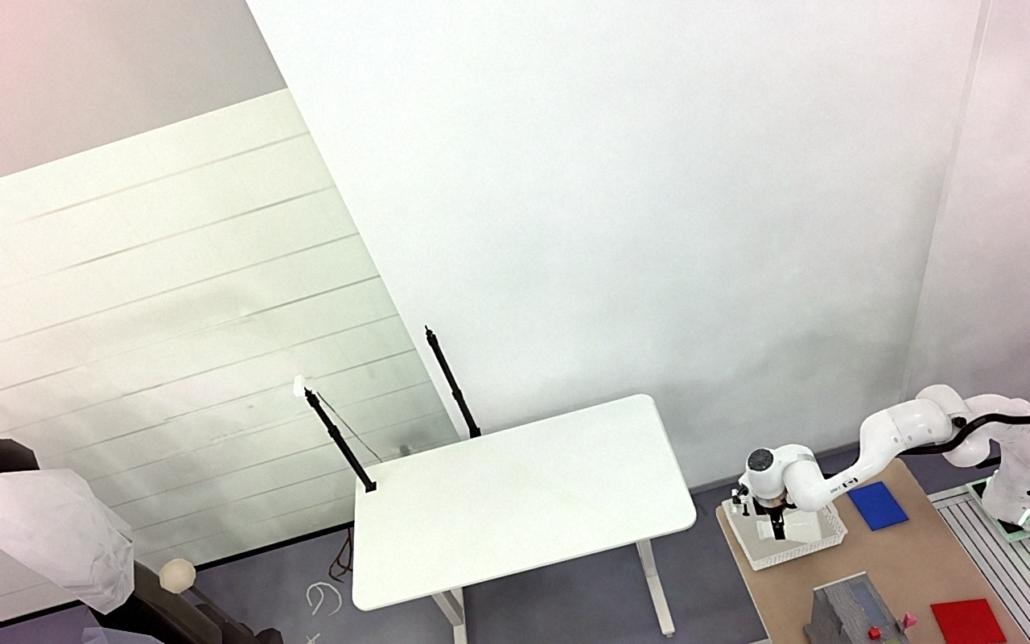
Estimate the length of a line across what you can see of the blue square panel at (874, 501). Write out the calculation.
Actual size ~ 13.7 cm
Edges: (864, 486), (890, 525)
Size in the image = sqrt((890 - 864)**2 + (525 - 486)**2) = 47 px
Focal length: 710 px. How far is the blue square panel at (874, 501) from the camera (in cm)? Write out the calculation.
Depth = focal length * actual size / size in the image = 710 * 13.7 / 47 = 207.0 cm
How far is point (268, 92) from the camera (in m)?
2.10
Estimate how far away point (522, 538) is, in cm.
232.8
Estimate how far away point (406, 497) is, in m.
2.55
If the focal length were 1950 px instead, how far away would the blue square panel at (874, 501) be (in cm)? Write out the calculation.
Depth = focal length * actual size / size in the image = 1950 * 13.7 / 47 = 568.4 cm
